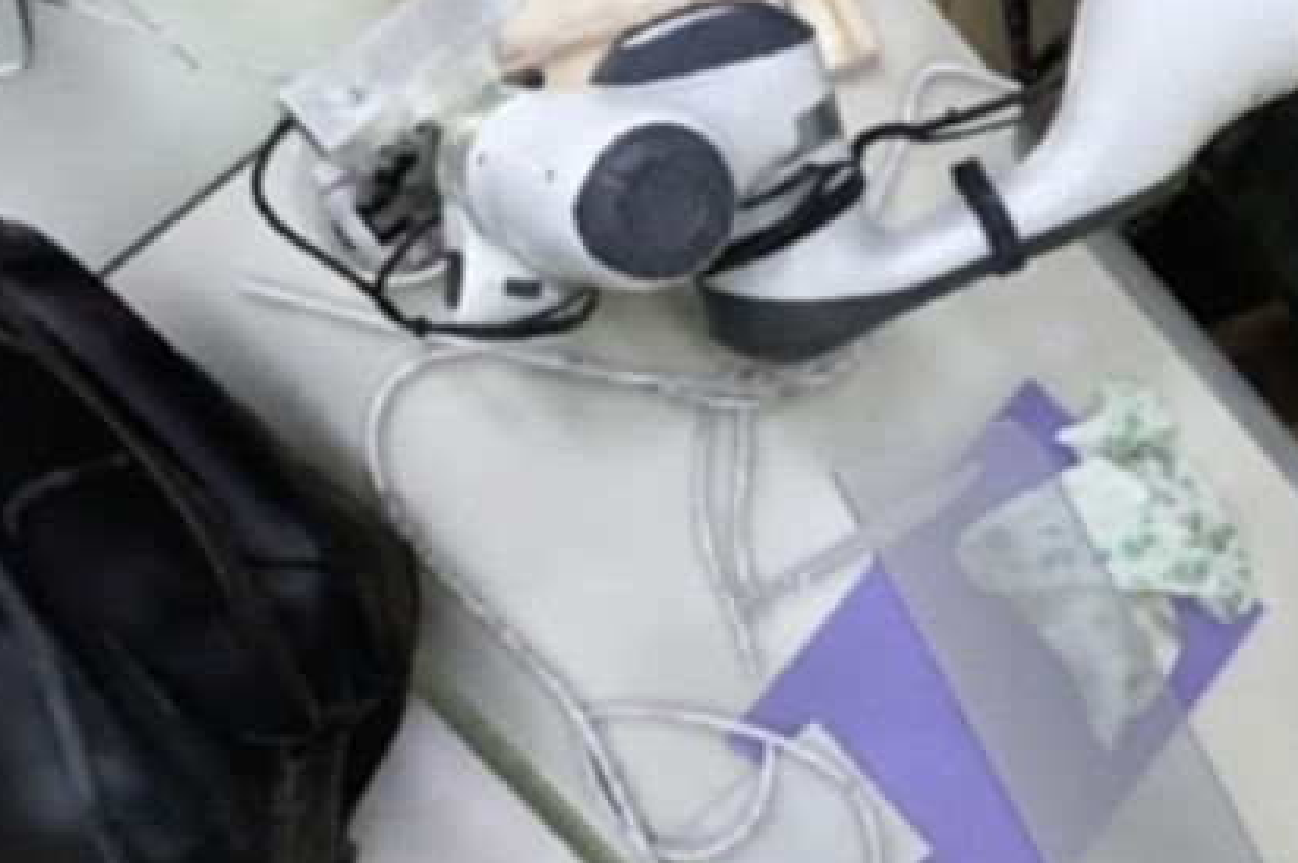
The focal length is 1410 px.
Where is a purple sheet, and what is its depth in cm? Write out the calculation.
Position in the image: (978, 858)
Edges: (809, 639), (1029, 834)
Size in pixels = √((1029 − 809)² + (834 − 639)²) = 294 px
Real size ≈ 21.6 cm
Distance = focal length × real size ÷ size in pixels = 1410 × 21.6 ÷ 294 = 103.6 cm
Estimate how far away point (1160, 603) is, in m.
1.052
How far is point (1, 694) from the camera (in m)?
0.461
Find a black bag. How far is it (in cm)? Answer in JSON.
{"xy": [26, 653], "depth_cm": 46.4}
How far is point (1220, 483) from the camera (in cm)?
107.9
